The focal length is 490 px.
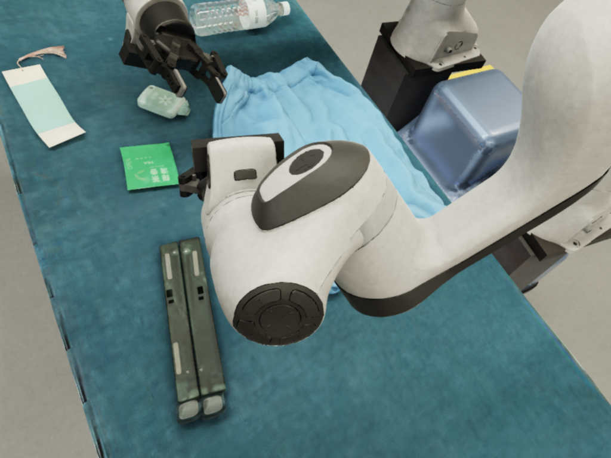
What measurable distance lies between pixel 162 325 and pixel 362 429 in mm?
317

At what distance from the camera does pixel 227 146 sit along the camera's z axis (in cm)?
46.1

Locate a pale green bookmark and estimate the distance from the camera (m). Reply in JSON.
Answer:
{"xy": [36, 81], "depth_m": 0.913}

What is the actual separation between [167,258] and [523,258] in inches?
25.35

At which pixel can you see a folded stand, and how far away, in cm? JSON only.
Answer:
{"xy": [187, 405], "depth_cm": 64.9}

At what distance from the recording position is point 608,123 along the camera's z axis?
1.102ft

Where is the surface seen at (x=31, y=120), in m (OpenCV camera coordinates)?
(-0.478, -0.189, 0.864)

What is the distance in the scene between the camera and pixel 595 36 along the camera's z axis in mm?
316

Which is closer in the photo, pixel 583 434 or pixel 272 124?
pixel 583 434

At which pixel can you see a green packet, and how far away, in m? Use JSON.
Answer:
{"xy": [161, 169], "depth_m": 0.850}

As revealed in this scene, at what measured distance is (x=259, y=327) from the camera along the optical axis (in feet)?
1.244

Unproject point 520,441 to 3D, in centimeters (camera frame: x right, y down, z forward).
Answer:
(31.0, 30.7, 71.5)

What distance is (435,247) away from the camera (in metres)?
0.442

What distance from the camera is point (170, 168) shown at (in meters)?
0.858

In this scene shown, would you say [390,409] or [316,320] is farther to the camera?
[390,409]

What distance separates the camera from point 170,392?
2.180 ft

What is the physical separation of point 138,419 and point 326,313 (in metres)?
0.303

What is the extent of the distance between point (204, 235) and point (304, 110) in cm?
56.4

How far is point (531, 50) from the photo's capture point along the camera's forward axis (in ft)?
1.211

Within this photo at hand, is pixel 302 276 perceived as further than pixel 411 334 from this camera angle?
No
